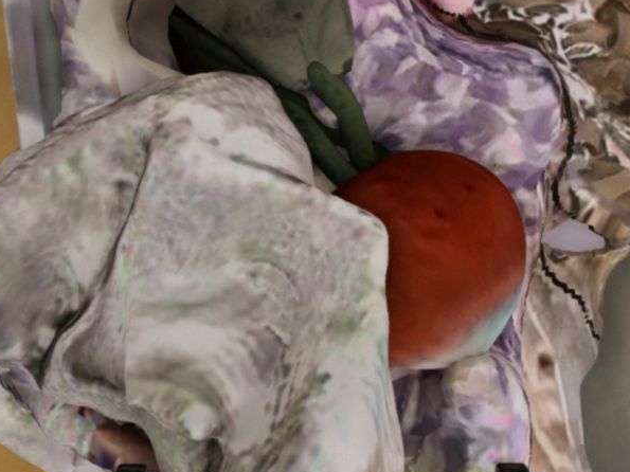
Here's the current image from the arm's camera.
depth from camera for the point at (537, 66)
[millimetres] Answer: ~228mm.
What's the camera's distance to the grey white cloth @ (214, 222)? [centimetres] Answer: ~17.8cm.
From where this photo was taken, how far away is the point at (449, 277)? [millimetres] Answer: ~191mm.
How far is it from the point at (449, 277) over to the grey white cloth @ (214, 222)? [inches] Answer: ~2.9in.
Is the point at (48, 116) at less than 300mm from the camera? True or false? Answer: True.
